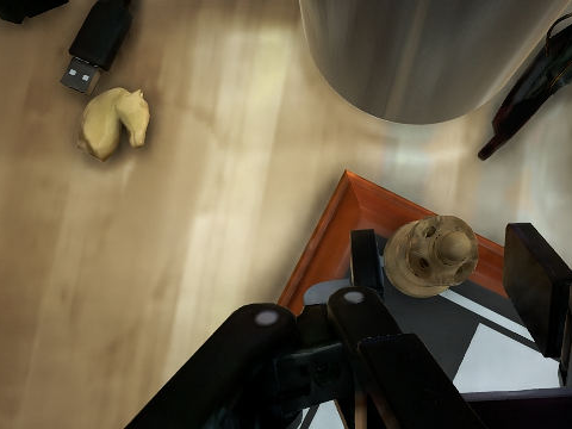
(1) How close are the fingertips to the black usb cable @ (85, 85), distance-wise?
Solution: 0.162 m.
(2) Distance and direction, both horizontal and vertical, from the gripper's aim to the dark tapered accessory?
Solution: 0.048 m to the right; 0.027 m up.
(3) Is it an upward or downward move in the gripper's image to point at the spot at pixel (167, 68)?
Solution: Up.
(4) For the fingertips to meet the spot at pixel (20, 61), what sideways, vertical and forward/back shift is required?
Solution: 0.161 m to the left; 0.044 m up; 0.102 m forward.
